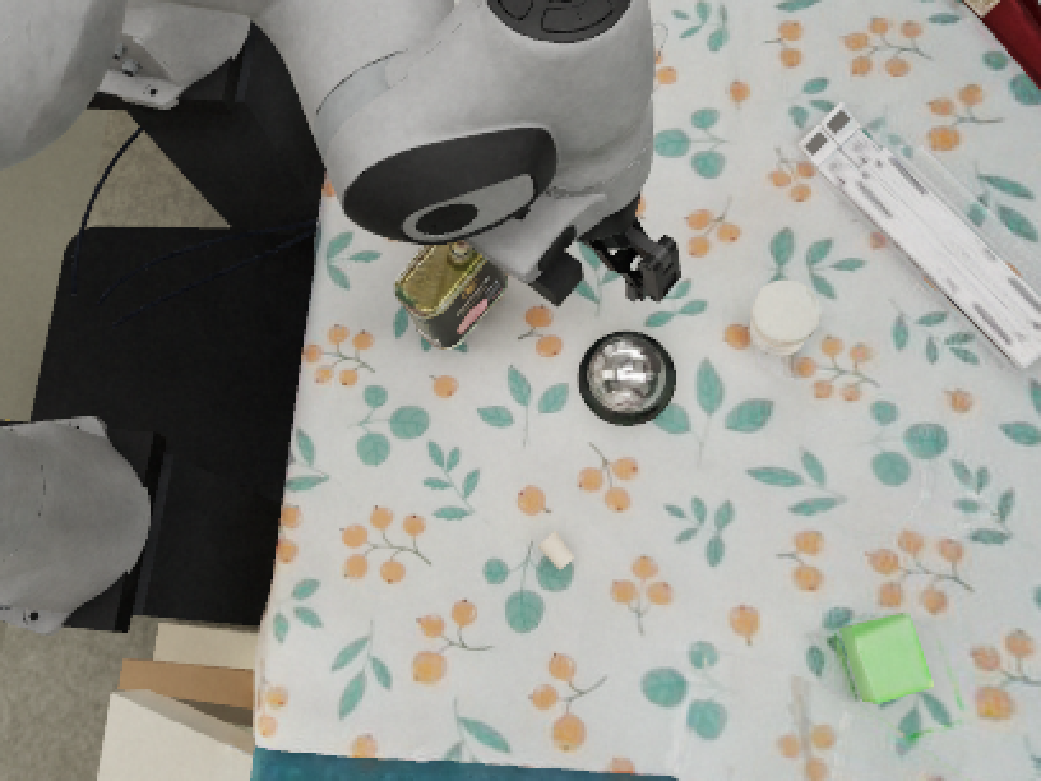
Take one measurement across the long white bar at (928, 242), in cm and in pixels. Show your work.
Real size ≈ 5.8 cm
Edge pixels: (909, 262), (956, 215)
Size in pixels = √((956 - 909)² + (262 - 215)²) = 66 px
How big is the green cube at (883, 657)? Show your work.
Real size ≈ 5.6 cm
Edge pixels: (852, 668), (921, 646)
Size in pixels = √((921 - 852)² + (668 - 646)²) = 72 px
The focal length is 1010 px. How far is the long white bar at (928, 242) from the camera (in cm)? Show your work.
Distance = focal length · real size / size in pixels = 1010 · 5.8 / 66 = 88.8 cm
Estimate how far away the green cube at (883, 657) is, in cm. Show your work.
Distance = focal length · real size / size in pixels = 1010 · 5.6 / 72 = 78.6 cm
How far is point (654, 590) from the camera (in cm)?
83.0
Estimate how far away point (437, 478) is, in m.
0.878
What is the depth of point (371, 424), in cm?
89.8
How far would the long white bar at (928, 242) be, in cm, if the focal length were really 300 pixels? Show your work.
Distance = focal length · real size / size in pixels = 300 · 5.8 / 66 = 26.4 cm
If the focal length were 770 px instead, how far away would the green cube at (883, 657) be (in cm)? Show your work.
Distance = focal length · real size / size in pixels = 770 · 5.6 / 72 = 59.9 cm
